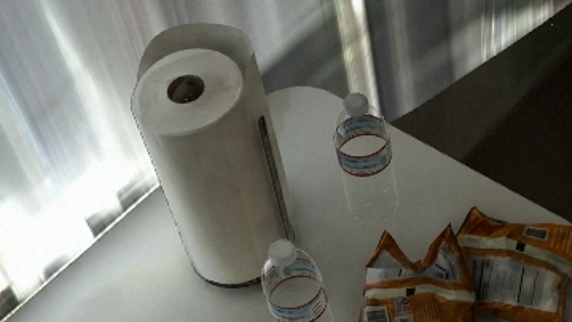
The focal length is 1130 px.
(1) Estimate the camera's range to the snack bag at <526, 265>. Measure in centimetres. Digits only.
Solution: 128
(2) Which of the point at <319, 297> and the point at <531, 212> is the camera farther from?
Solution: point at <531, 212>
(3) Let me know the depth of the point at <211, 169>. Measure in centimetres. Digits only.
Solution: 120
(4) Give me the range from the camera to the point at <343, 196>. Measure in centimetres. Digits only.
Solution: 144
(5) Judging from the image, how far is the point at <211, 169> from the snack bag at <526, 265>? Measure in centimetres. Digits only.
Solution: 38
(6) Can you tell how far the paper towel holder at <266, 141> is from the camera? Measure in centimetres. Digits only.
Solution: 125
